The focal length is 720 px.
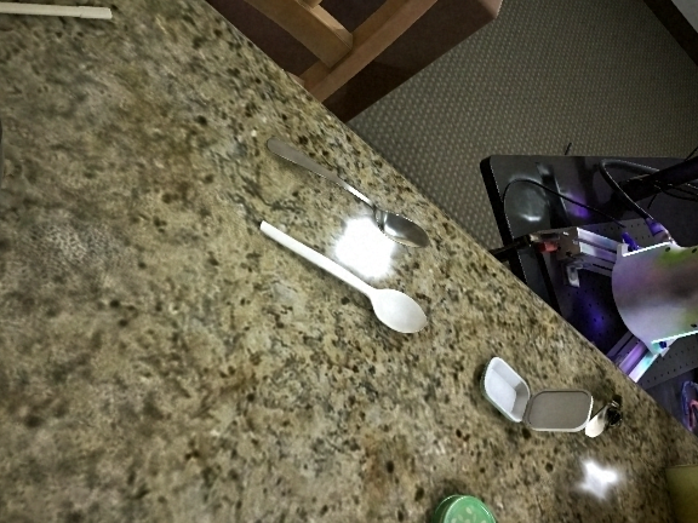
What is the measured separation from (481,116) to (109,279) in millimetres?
2230

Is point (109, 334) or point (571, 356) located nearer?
point (109, 334)

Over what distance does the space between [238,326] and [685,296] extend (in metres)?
0.825

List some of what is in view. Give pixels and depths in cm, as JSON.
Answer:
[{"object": "thin white rod", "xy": [67, 12], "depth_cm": 50.7}, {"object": "white plastic spoon", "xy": [405, 312], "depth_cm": 63.0}, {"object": "silver spoon", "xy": [398, 228], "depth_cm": 66.2}]

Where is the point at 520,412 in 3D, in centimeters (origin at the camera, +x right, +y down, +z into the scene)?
(16.0, 14.1, 68.6)

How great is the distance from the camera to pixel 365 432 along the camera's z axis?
57.4 cm

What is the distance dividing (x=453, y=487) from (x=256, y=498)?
196 mm

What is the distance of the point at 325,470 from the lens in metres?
0.540

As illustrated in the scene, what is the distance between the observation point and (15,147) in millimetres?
460

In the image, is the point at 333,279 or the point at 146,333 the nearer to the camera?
the point at 146,333

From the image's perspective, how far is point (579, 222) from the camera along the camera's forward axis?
130.9 cm

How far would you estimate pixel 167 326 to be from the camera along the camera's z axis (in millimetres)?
492

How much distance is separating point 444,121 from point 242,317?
198.0 centimetres

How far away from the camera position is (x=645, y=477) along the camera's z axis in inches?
31.43

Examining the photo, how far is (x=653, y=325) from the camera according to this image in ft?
3.808

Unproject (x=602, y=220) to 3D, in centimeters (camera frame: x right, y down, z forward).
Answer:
(46.8, -7.5, 136.0)

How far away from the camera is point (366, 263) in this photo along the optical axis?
0.629 meters

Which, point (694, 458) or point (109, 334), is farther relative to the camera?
point (694, 458)
